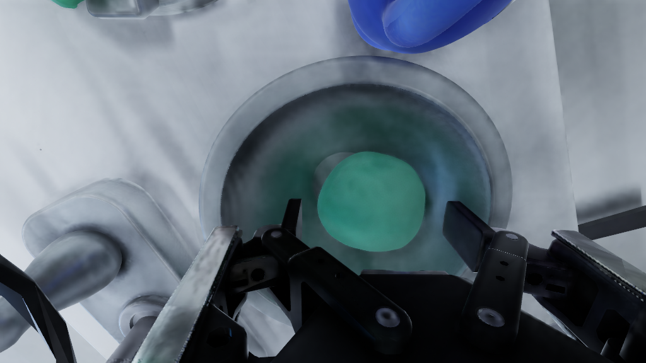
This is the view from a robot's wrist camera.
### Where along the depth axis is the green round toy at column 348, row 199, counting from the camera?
15.3 cm.

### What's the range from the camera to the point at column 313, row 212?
21.0 cm.

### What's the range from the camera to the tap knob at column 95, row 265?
11.6 cm.

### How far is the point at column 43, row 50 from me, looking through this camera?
11.6 cm.

